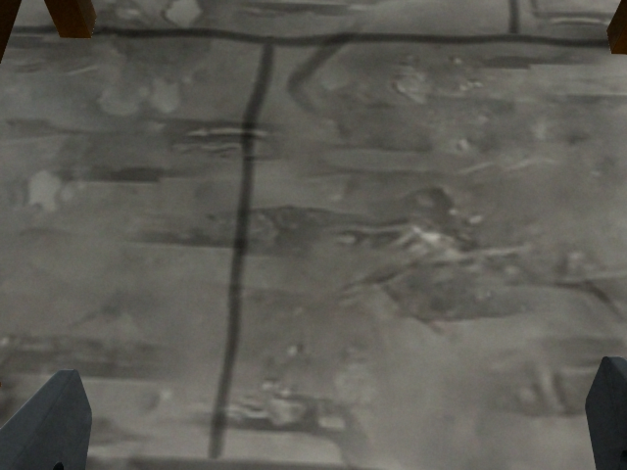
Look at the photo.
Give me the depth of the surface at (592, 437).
roughly 12.4 centimetres
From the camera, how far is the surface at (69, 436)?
roughly 11.7 centimetres
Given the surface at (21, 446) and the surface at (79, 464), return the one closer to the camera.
the surface at (21, 446)
